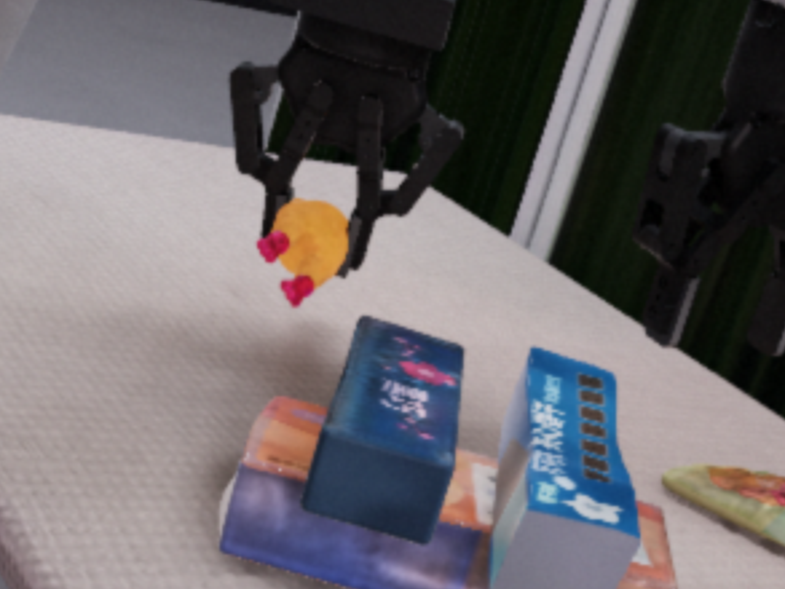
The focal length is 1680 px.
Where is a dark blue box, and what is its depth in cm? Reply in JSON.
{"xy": [376, 429], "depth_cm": 68.6}
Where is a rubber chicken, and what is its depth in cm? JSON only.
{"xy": [322, 239], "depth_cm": 93.4}
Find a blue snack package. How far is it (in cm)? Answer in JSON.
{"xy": [561, 416], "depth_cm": 77.9}
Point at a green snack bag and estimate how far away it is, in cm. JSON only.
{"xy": [780, 496], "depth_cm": 93.9}
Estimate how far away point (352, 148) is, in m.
0.94
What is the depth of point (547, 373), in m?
0.82
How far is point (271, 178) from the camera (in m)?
0.94
